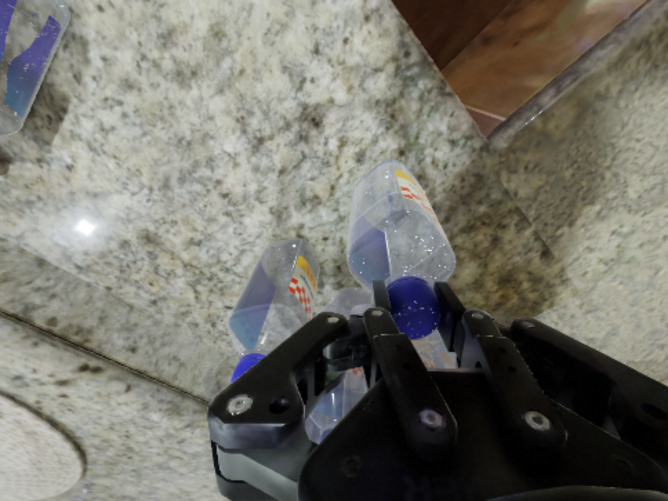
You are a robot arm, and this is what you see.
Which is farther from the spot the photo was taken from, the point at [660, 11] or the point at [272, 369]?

the point at [660, 11]

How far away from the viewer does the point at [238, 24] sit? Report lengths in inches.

10.1 inches

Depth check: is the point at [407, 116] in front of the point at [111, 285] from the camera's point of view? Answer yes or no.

yes

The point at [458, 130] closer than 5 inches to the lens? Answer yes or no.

no

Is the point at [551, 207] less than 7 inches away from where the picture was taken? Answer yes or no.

no

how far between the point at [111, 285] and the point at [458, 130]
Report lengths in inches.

18.7 inches

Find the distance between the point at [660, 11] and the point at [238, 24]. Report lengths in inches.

14.2 inches

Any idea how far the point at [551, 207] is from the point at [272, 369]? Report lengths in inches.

14.4 inches

